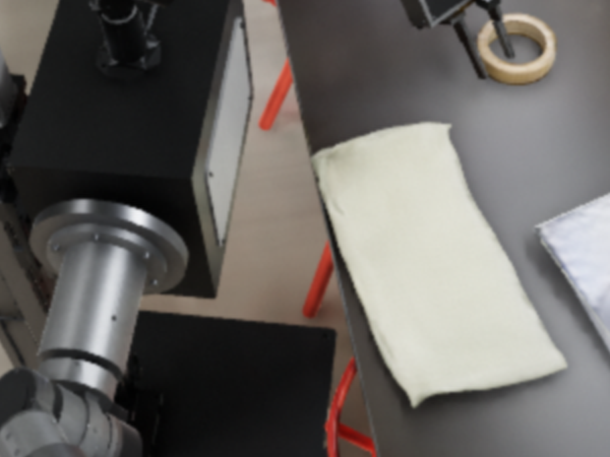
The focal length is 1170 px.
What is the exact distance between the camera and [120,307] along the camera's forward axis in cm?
108.5

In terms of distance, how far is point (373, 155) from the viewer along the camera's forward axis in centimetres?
147.9

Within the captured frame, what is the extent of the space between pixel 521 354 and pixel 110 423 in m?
0.493

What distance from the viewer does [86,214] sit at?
1.082 metres

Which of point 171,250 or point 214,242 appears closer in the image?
point 171,250

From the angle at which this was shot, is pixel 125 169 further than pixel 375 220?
No

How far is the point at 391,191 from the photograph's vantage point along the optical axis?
4.782 feet

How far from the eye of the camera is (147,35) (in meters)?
1.161

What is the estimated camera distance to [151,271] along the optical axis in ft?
3.740

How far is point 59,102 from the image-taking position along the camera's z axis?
1.139 metres

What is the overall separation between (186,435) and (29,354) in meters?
0.426

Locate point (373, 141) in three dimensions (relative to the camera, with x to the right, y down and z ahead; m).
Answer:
(0.086, -0.110, 1.482)

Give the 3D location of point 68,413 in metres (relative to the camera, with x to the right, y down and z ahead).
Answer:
(-0.204, 0.160, 1.007)

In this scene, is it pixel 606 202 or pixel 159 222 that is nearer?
pixel 159 222

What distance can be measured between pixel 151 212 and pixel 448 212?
44.0 cm

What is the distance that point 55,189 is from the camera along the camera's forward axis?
1.126 metres

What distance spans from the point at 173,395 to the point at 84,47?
103.1 cm
